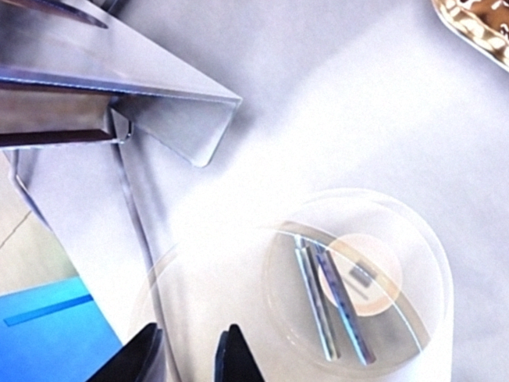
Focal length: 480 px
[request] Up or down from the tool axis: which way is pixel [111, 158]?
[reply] down
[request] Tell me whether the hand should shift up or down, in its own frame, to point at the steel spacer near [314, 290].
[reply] down
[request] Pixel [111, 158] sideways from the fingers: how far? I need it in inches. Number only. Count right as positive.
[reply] -2.4
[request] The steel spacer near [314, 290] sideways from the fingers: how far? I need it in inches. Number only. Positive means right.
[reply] 1.3
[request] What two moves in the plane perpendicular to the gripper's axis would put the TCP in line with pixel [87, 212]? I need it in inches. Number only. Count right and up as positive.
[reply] -2.9, -1.8
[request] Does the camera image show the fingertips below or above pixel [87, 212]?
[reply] below
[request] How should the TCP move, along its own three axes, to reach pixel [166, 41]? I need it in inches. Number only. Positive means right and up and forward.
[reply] -1.1, 1.4, 5.9
